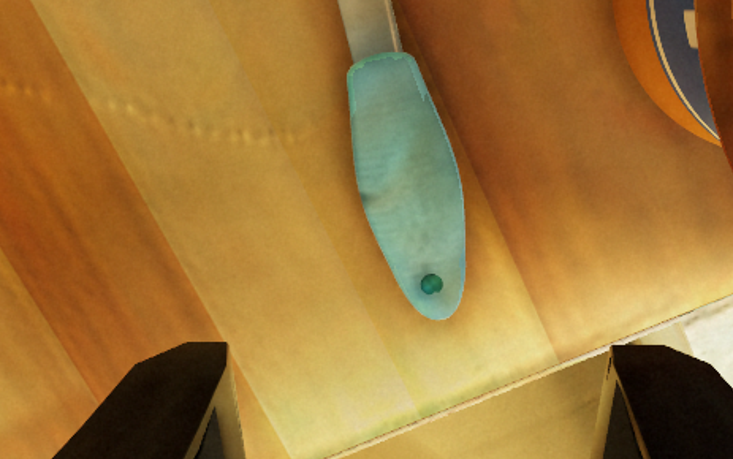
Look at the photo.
The ladle at (x=421, y=223) is how far from the camera?
13.3 centimeters
Point (x=497, y=190) is how far from the camera?
14.0 centimeters
Point (x=684, y=152) is how far from the camera?
13.5 centimeters
Point (x=421, y=320) is how far from the camera?
14.9 centimeters
Point (x=368, y=301) is how far from the camera?
14.9 centimeters
Point (x=91, y=206) is how far from the camera?
14.8 centimeters
